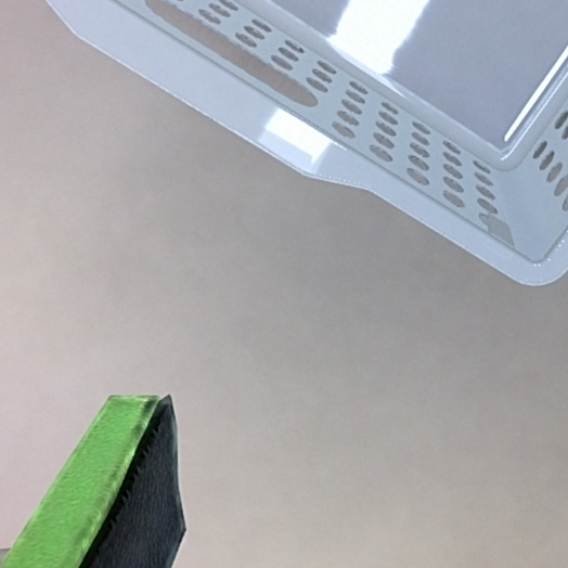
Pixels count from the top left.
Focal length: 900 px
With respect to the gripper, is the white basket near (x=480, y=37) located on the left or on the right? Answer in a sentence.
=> Relative to the gripper, the white basket is on the right.
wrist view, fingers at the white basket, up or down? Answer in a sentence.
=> For the jaws to point directly at the white basket, the camera frame direction is up.
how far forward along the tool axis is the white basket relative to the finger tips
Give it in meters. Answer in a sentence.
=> Only counting the approach direction, the white basket is forward of the fingertip plane by 0.19 metres.
